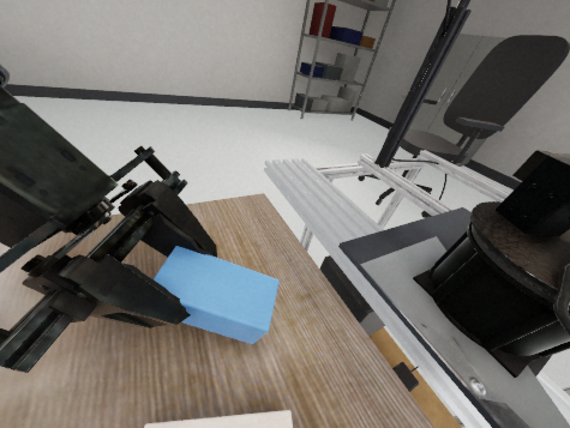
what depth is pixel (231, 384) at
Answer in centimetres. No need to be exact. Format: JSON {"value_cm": 12}
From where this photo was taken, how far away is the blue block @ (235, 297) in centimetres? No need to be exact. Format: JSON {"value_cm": 11}
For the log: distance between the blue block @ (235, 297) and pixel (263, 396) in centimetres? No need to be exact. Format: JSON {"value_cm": 6}
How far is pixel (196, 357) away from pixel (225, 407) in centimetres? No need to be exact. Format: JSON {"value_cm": 3}
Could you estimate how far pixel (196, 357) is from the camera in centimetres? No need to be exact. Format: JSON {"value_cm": 13}
